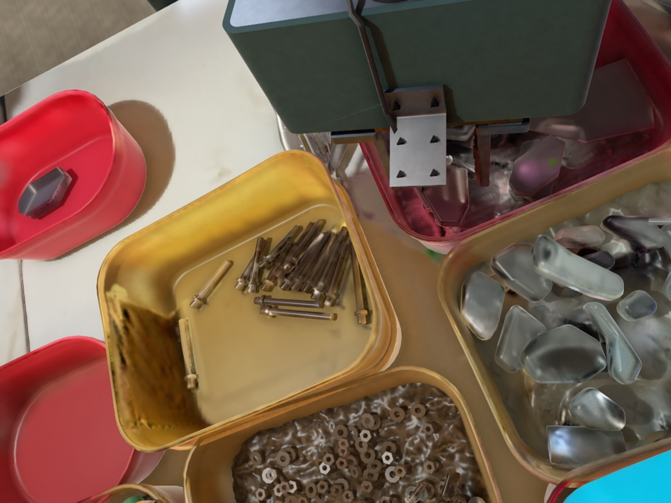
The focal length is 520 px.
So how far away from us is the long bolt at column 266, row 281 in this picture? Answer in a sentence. From the viewpoint of this photo, the long bolt at column 266, row 281 is 16 inches away.
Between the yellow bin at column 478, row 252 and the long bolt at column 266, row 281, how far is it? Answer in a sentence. The real-world distance between the long bolt at column 266, row 281 and the yellow bin at column 478, row 252 is approximately 6 inches.
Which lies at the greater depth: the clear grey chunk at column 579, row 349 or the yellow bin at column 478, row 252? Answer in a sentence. When the clear grey chunk at column 579, row 349 and the yellow bin at column 478, row 252 are compared by camera distance, the farther is the yellow bin.
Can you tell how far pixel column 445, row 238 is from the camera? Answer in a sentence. As far as I can tell, pixel column 445, row 238 is 13 inches from the camera.
